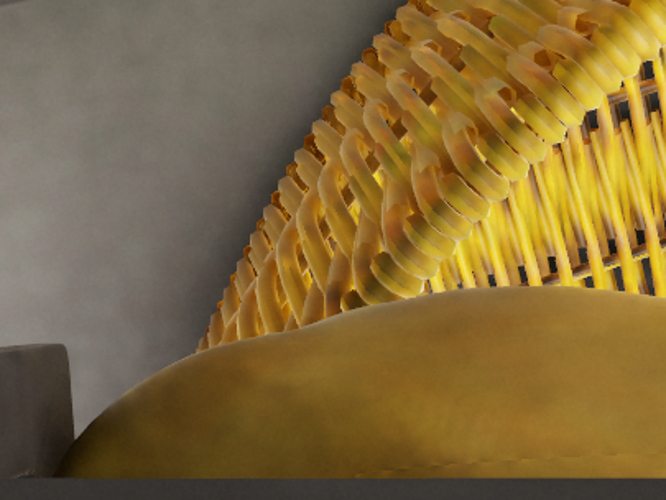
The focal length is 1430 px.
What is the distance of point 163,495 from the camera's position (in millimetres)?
49

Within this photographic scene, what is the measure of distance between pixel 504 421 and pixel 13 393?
0.122ft

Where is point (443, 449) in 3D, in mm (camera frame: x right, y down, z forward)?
(8, 14, 100)

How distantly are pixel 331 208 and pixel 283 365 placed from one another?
0.258 ft

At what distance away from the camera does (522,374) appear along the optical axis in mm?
105

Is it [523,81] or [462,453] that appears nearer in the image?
[462,453]

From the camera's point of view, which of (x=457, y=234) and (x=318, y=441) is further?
(x=457, y=234)

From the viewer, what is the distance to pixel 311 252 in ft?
0.62

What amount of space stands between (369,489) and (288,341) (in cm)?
6.7

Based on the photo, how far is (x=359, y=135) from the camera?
0.20 m

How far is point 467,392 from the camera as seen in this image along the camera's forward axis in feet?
0.34

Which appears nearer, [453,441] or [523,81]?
[453,441]

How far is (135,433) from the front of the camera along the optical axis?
113mm

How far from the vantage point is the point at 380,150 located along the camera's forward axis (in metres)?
0.19

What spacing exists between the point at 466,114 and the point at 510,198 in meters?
0.08

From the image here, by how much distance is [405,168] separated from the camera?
0.18 m

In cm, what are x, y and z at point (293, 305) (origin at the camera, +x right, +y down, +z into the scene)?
(-0.5, 0.7, 18.5)
